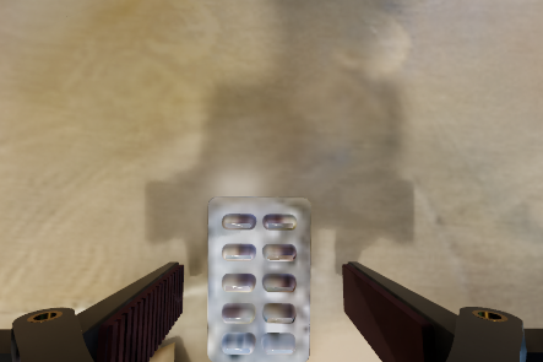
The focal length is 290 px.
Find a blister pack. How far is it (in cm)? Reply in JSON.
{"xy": [249, 303], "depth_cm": 16.6}
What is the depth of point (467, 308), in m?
0.066
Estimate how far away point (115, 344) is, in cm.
7.3
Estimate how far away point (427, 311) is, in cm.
7.8
